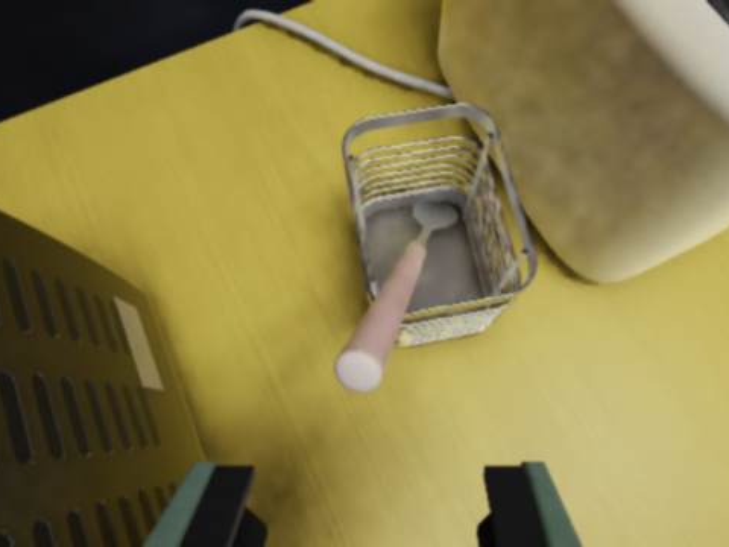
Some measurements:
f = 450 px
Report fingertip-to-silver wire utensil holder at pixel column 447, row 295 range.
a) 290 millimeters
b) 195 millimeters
b
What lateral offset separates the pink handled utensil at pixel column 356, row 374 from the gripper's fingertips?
Left 7 millimeters
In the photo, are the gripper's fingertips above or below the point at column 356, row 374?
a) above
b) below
b
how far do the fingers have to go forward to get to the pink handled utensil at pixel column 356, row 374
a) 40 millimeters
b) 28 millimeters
a
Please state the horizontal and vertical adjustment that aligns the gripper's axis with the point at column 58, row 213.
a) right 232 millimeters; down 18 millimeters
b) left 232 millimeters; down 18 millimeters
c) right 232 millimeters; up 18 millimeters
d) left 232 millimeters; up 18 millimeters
b
